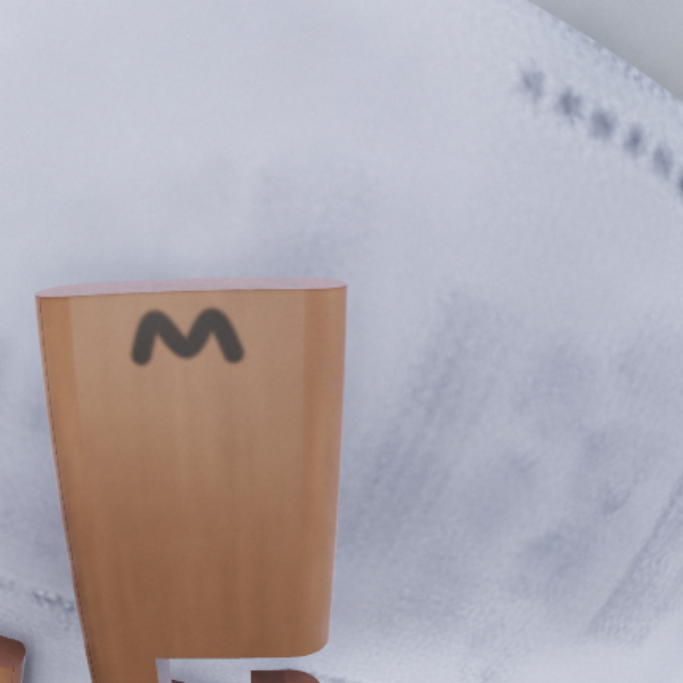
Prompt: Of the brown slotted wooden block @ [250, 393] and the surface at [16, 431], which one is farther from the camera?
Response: surface at [16, 431]

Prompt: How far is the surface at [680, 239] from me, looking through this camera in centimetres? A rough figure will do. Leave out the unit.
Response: 11

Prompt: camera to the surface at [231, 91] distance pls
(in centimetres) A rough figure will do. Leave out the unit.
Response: 9

